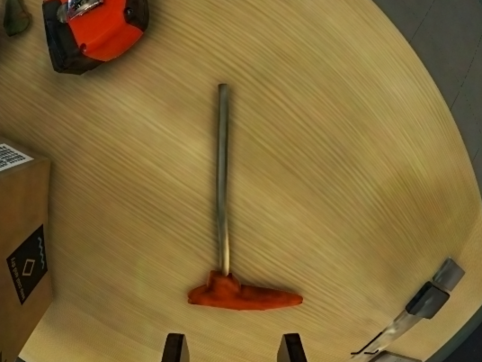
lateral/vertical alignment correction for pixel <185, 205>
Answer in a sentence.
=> The lateral and vertical move bringing the gripper in line with pixel <185, 205> is 1.5 inches to the left and 0.5 inches up.
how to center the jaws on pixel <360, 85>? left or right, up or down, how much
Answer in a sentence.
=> To face pixel <360, 85> head-on, the hand should translate 4.4 inches to the right and 4.9 inches up.
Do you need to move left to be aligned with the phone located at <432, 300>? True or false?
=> False.
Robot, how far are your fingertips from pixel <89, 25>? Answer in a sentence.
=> The Euclidean distance from the gripper fingertips to pixel <89, 25> is 8.0 inches.
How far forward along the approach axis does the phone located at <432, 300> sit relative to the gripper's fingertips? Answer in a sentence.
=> The approach-axis offset between the TCP and the phone located at <432, 300> is 4.5 inches.
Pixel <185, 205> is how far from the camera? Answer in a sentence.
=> Pixel <185, 205> has a depth from the camera of 7.9 inches.
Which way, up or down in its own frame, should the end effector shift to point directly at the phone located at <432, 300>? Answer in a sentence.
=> In the end effector's frame, pointing straight at the phone located at <432, 300> requires the gripper to move down.
